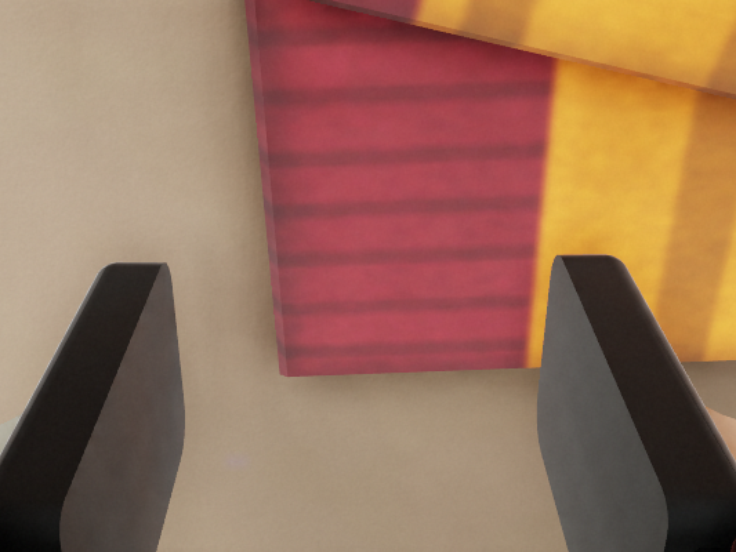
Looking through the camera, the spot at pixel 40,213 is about 0.113 m away.
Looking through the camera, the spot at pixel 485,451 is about 0.139 m away.
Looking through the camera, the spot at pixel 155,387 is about 0.084 m away.
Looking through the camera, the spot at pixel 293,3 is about 0.095 m away.
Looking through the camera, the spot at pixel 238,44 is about 0.102 m away.
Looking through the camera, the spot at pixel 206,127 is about 0.108 m away.
